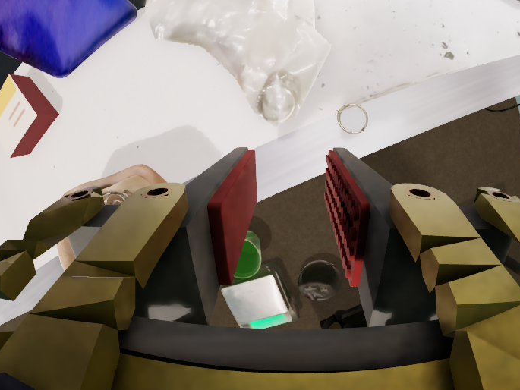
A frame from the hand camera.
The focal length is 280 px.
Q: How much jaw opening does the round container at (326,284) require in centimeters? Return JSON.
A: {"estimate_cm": 9.6}
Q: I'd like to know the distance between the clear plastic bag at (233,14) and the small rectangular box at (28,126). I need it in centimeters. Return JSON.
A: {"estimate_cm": 16.5}
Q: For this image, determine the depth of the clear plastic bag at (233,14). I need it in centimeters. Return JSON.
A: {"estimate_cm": 13.3}
